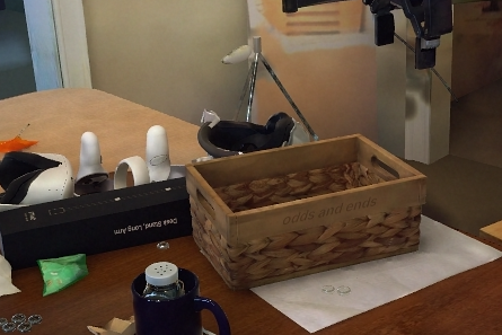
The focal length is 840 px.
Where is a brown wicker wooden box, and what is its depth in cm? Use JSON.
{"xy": [302, 188], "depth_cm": 134.2}
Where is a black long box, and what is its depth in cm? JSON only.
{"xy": [59, 235], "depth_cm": 126.8}
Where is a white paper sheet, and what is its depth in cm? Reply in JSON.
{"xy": [395, 276], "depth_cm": 116.7}
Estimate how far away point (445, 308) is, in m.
1.087
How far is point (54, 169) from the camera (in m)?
1.396
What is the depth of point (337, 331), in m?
1.056
